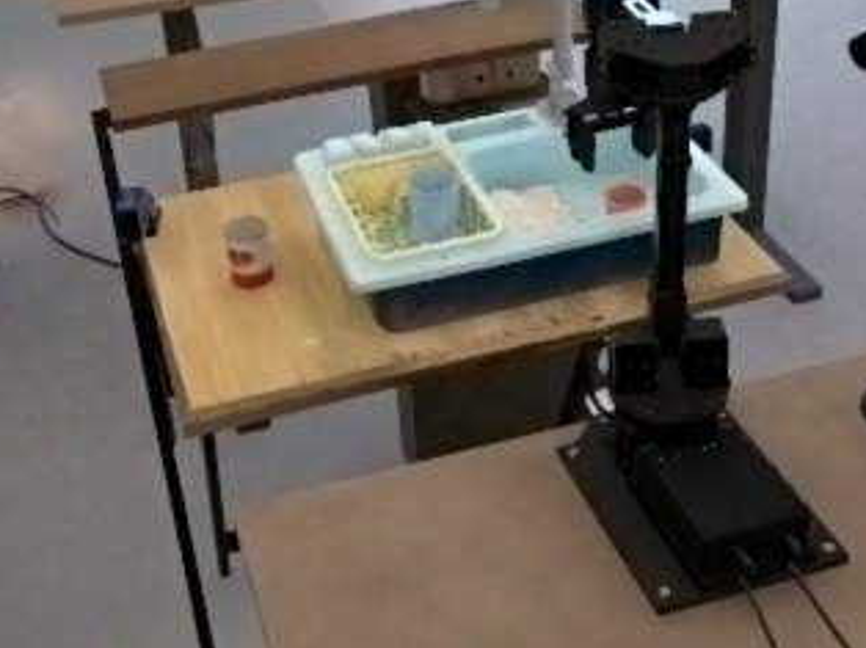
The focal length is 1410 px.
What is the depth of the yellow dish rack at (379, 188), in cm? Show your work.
Actual span ≈ 13.4 cm
Opposite edges: (345, 217), (479, 190)
Span in pixels = √((479 - 345)² + (217 - 190)²) = 137 px
Distance = focal length × actual span / span in pixels = 1410 × 13.4 / 137 = 137.9 cm
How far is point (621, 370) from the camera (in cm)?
113.0
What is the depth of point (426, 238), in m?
1.378
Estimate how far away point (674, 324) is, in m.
1.115
